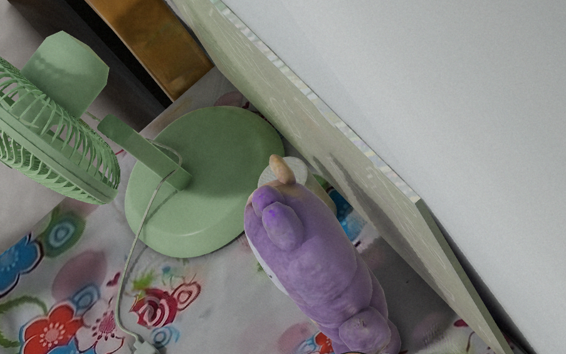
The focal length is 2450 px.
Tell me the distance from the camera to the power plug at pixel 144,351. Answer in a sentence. The power plug at pixel 144,351 has a depth from the camera of 251cm.
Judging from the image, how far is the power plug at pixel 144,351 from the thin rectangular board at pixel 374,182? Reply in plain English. Straight-line distance, the power plug at pixel 144,351 to the thin rectangular board at pixel 374,182: 40cm.
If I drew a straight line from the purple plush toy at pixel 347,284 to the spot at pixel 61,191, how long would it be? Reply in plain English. Straight-line distance, the purple plush toy at pixel 347,284 to the spot at pixel 61,191: 32cm.
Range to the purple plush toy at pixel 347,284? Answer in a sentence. The camera's distance to the purple plush toy at pixel 347,284 comes out to 230cm.
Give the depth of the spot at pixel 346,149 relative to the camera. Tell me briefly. The spot at pixel 346,149 sits 223cm from the camera.
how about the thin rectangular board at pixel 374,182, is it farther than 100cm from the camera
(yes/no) yes
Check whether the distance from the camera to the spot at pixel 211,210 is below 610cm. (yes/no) yes
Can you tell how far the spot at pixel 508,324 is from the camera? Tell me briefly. The depth of the spot at pixel 508,324 is 233cm.
